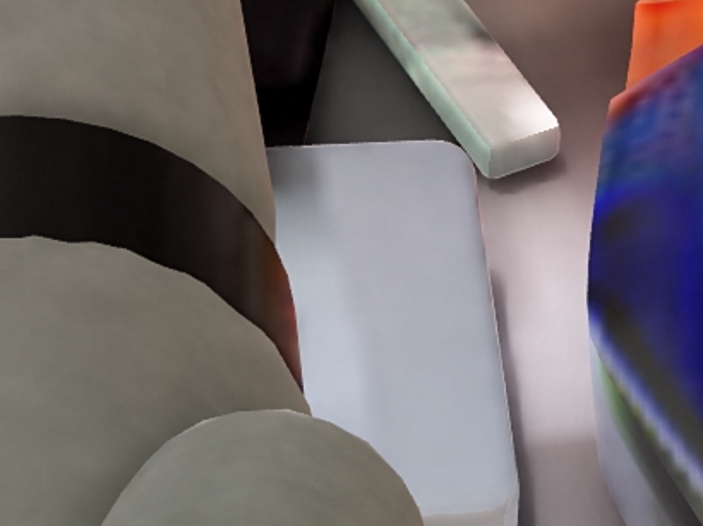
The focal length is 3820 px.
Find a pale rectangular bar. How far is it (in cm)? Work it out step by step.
Position in the image: (458, 74)
Edge pixels: (399, 62), (471, 9)
Size in the image = sqrt((471 - 399)^2 + (62 - 9)^2) = 89 px
Actual size: about 1.9 cm
Depth = focal length * actual size / size in the image = 3820 * 1.9 / 89 = 81.6 cm
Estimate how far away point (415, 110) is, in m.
0.80
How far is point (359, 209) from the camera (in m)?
0.74
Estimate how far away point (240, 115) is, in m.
0.43
